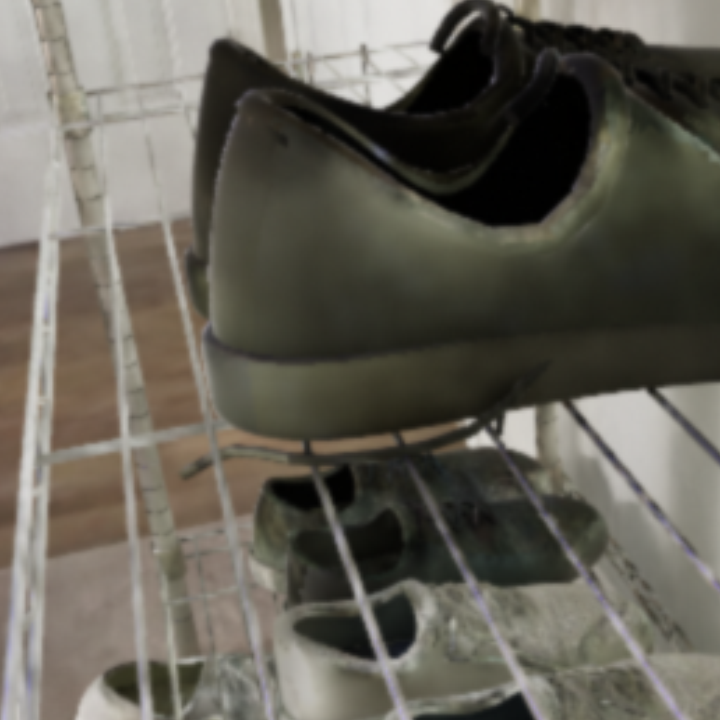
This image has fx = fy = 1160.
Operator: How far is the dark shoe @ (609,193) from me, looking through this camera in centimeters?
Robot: 34.8
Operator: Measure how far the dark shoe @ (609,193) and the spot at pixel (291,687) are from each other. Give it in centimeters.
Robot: 56.8
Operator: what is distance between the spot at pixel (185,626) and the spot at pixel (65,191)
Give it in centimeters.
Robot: 143.5
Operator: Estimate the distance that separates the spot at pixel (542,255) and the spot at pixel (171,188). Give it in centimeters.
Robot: 213.4
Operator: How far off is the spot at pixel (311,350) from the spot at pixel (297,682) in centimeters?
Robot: 50.2
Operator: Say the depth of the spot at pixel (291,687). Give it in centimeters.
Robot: 82.4
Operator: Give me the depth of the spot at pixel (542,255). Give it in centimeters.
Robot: 34.4
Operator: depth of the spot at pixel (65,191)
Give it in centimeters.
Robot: 235.4
